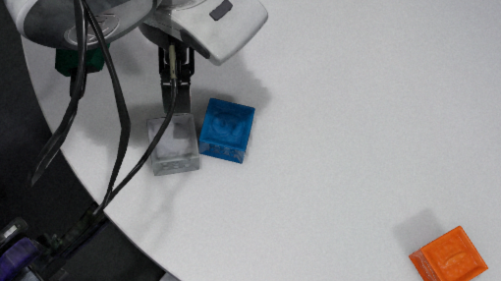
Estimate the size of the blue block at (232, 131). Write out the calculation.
Physical size ~ 5.5 cm
Edge pixels: (202, 124), (249, 136)
Apparent size = sqrt((249 - 202)**2 + (136 - 124)**2) = 49 px
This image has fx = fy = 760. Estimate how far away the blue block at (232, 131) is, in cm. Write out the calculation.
Depth = focal length * physical size / apparent size = 760 * 5.5 / 49 = 85.3 cm
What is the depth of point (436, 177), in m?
0.905
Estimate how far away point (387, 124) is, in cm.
92.8
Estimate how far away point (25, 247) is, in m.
0.791
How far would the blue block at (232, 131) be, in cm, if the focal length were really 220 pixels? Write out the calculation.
Depth = focal length * physical size / apparent size = 220 * 5.5 / 49 = 24.7 cm
